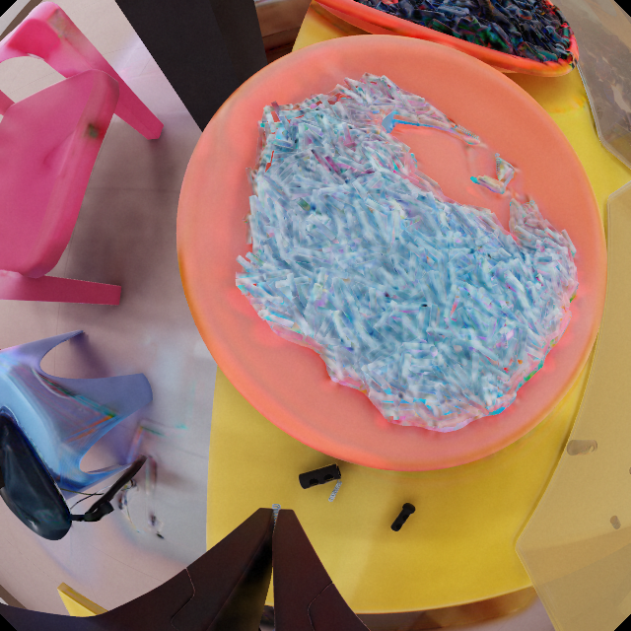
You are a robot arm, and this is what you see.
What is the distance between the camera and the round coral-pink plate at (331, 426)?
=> 0.106 metres
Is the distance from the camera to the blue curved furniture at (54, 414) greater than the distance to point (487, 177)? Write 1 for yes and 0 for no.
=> 1
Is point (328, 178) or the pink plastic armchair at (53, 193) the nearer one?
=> point (328, 178)
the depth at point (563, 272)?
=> 0.105 metres
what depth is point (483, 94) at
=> 0.109 metres
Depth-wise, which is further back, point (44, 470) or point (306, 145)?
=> point (44, 470)
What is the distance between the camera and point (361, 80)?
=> 0.112 metres
